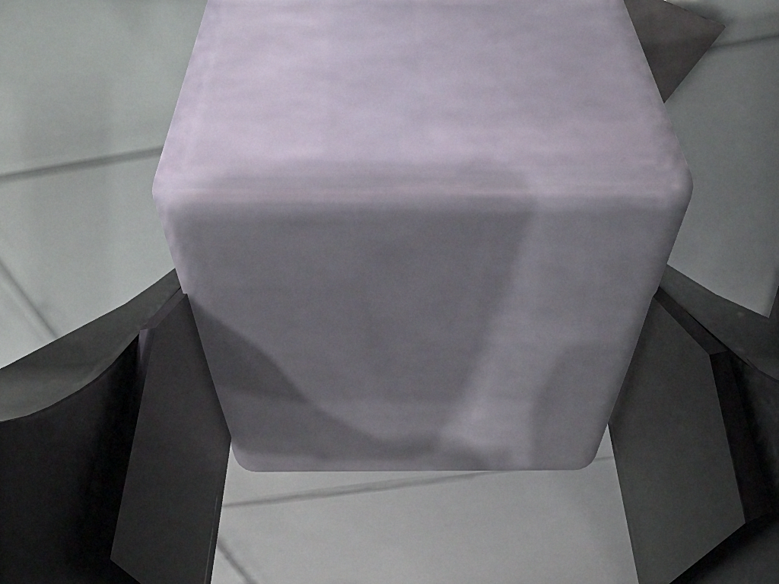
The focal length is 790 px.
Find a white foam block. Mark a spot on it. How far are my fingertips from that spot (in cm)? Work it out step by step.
Where the fingertips would meet: pixel (412, 231), depth ≈ 14.6 cm
White foam block: pixel (417, 284), depth ≈ 10.8 cm
Ahead = object depth − fingertip depth = 10.8 − 14.6 = -3.8 cm
Right of the fingertips ≈ -0.1 cm
Down from the fingertips ≈ 1.0 cm
Total distance = √(ahead² + right² + down²) = √((-3.8)² + (-0.1)² + 1.0²) = 3.9 cm
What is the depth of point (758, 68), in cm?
51.9
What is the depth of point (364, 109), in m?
0.106
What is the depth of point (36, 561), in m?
0.074
